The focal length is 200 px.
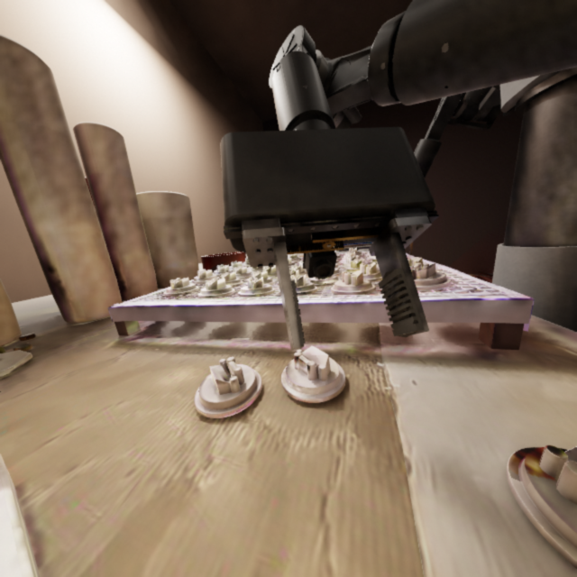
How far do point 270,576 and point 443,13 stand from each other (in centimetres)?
31.9

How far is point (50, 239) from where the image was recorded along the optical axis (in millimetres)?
431

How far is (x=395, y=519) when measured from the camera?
0.348 ft

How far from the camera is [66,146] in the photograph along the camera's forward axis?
17.14 inches

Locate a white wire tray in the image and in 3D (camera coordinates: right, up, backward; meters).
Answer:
[456, 306], at (0.190, -0.021, -0.227)

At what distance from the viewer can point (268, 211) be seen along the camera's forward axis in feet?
0.402

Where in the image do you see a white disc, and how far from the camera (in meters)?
(342, 287), 0.297 meters

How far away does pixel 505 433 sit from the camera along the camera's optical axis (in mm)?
141

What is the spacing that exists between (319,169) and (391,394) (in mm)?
198

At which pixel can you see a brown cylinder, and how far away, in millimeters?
(30, 118), 388 millimeters

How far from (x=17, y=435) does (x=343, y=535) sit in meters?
0.286

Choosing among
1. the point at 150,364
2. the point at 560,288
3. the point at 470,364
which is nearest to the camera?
the point at 470,364

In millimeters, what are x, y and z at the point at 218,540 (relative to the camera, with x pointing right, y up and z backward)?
(-36, -131, -105)

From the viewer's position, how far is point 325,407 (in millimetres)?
179

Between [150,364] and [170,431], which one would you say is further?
[150,364]

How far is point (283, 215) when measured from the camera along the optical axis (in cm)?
12.5

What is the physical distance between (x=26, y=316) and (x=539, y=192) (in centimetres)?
134.0

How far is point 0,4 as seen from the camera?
34.69 inches

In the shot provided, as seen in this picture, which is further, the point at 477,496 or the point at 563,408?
the point at 563,408

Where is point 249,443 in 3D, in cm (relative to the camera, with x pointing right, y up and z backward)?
(-3.0, -11.8, -15.4)
